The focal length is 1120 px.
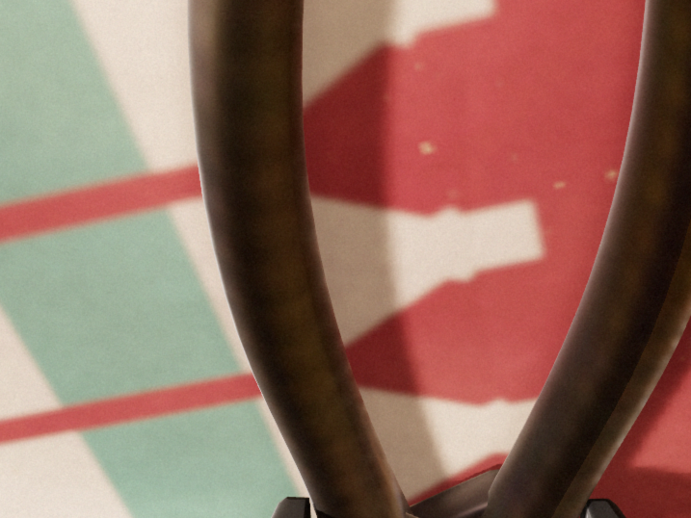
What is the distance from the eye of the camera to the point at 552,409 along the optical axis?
114 millimetres

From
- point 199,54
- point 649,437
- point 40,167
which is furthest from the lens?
point 649,437

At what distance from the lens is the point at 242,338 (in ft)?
0.342

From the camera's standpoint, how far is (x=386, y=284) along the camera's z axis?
11.5cm

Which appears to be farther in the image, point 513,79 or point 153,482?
point 153,482

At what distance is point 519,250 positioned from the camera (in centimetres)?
11.2

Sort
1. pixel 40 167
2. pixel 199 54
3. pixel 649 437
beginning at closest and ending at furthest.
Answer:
pixel 199 54 → pixel 40 167 → pixel 649 437

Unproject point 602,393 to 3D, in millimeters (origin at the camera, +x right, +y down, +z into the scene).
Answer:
(25, 13, 108)

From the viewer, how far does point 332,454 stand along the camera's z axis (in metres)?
0.114

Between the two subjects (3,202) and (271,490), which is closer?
(3,202)

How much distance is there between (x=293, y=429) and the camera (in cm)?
11.1

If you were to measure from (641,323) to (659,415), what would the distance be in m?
0.030

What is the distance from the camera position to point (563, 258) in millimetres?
113

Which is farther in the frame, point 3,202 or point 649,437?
point 649,437

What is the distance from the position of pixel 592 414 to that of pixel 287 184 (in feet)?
0.131

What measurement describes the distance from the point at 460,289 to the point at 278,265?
0.025m

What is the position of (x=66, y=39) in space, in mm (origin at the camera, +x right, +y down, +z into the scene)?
(-24, -19, 98)

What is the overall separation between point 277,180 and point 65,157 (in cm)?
2.5

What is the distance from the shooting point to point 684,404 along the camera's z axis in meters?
0.126

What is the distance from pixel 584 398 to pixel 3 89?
62 millimetres

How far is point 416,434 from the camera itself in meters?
0.130

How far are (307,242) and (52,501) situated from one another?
6.0 cm

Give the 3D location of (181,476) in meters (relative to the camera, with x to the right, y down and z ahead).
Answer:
(-0.020, 0.026, 0.135)
